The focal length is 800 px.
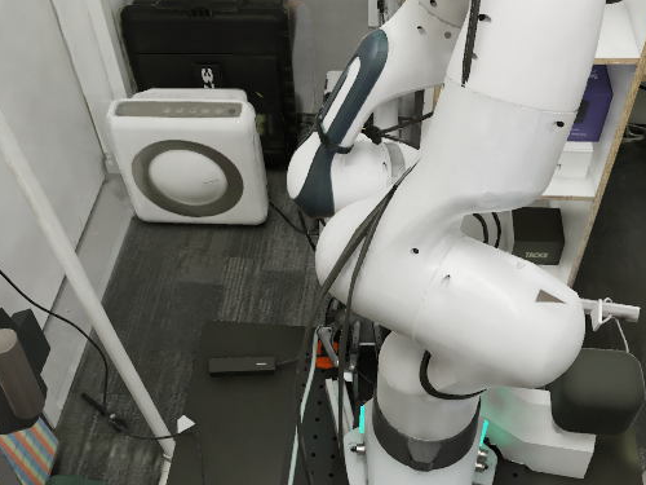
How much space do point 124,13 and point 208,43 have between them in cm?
25.7

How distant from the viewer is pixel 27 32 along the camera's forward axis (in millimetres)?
2066

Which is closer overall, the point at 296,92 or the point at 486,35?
the point at 486,35

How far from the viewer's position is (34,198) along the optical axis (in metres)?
1.270

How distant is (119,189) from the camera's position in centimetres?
264.2

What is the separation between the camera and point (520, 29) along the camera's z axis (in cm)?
61.3

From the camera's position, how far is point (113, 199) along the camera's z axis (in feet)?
8.568

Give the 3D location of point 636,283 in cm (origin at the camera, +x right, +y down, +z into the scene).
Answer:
(88.0, 11.7, 233.4)

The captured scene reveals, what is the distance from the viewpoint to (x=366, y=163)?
976 mm

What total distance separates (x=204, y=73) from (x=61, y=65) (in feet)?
1.378

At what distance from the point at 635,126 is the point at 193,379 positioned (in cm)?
201.1

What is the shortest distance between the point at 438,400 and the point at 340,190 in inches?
11.46

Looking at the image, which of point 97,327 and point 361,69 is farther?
point 97,327

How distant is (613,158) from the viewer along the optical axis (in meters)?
1.398

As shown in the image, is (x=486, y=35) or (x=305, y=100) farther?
(x=305, y=100)

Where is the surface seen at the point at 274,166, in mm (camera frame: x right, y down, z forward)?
(-164, -256, 2697)

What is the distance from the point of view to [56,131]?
2.274 m
